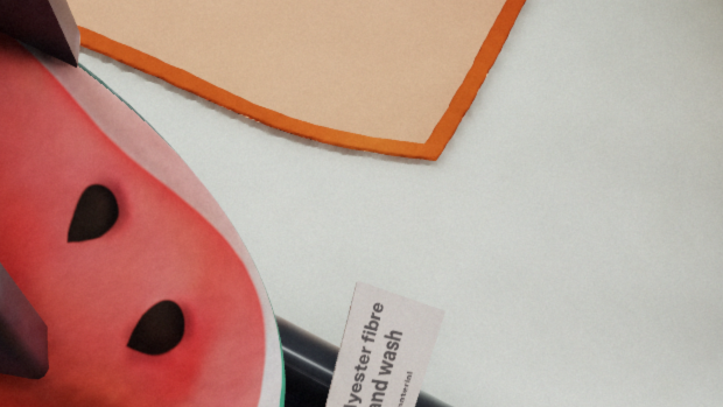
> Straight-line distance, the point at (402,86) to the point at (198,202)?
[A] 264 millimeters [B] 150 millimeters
B
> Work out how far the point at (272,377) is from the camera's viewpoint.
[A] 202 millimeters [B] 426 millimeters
A
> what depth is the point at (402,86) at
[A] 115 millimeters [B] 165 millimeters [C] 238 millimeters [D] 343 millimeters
D
